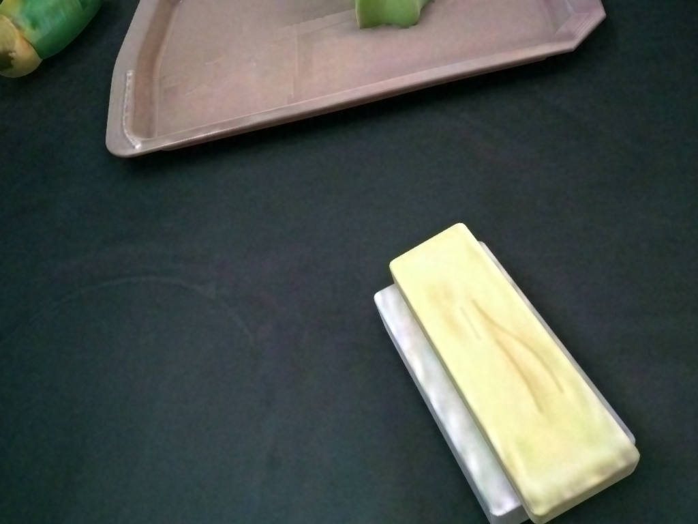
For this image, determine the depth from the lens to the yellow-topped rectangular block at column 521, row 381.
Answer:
Roughly 13.4 centimeters.
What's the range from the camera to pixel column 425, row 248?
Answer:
I'd say 16.2 centimeters.
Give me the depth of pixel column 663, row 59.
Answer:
Pixel column 663, row 59 sits about 22.4 centimeters away.
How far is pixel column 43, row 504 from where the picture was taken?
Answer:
The camera is 18.0 centimeters from pixel column 43, row 504.
